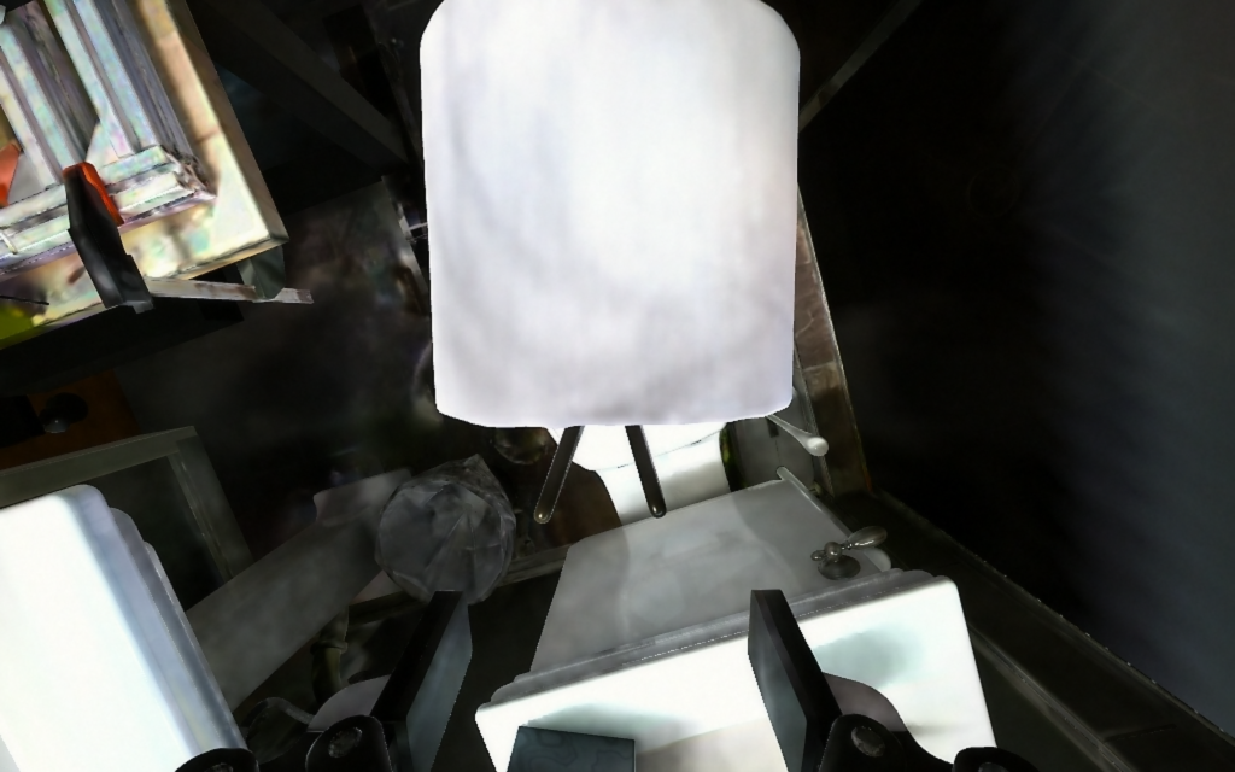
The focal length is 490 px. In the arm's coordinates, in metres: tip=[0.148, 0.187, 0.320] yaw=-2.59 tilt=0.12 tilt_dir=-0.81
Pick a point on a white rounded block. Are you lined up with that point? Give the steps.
White rounded block: at (684, 241)
Where the gripper would land: (622, 410)
Error right in the picture ~ 0.019 m
Error up in the picture ~ 0.098 m
Picture right, in the arm's axes = (cos(yaw), sin(yaw)) = (cos(-2.59), sin(-2.59)) = (-0.852, -0.524)
Picture up, in the arm's axes = (-sin(yaw), cos(yaw)) = (0.524, -0.852)
Move = error right * picture right + error up * picture up = 0.019 * (-0.852, -0.524) + 0.098 * (0.524, -0.852) = (0.035, -0.093) m
Target = tip + move = (0.148, 0.187) + (0.035, -0.093) = (0.183, 0.094) m
Distance to move = sqrt(0.035**2 + (-0.093)**2) = 0.099 m
Lined up (within 0.02 m)? 0.099 >= 0.02, so no
